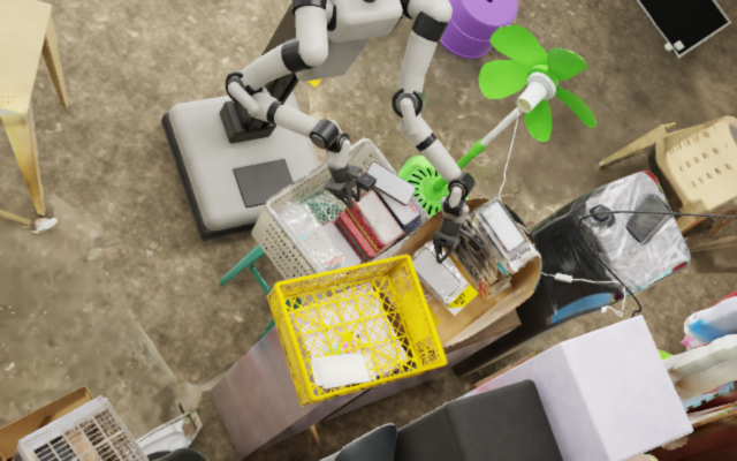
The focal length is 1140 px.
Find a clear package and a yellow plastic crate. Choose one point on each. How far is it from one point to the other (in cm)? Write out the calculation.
Clear package: pixel (439, 286), depth ≈ 337.3 cm
Yellow plastic crate: pixel (404, 308), depth ≈ 313.3 cm
Difference across the image ≈ 12.0 cm
Depth difference = 337.3 − 313.3 = 24.0 cm
Straight-line distance = √(difference across the image² + depth difference²) = √(12.0² + 24.0²) = 26.8 cm
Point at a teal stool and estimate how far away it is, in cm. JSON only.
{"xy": [253, 252], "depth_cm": 368.8}
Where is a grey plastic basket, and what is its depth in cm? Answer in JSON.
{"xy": [35, 443], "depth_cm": 287.3}
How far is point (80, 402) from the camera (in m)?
3.183
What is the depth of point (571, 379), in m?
2.576
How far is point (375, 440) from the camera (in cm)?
276.2
